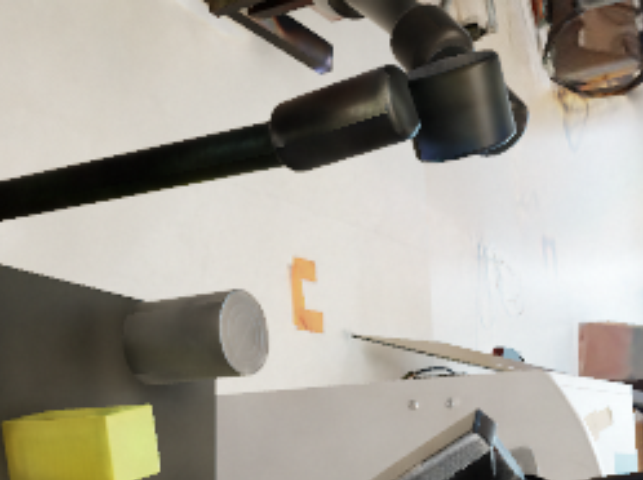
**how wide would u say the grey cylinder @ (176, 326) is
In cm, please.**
The grey cylinder @ (176, 326): about 4.2 cm.

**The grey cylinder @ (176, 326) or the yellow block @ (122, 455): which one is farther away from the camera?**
The grey cylinder, by depth.

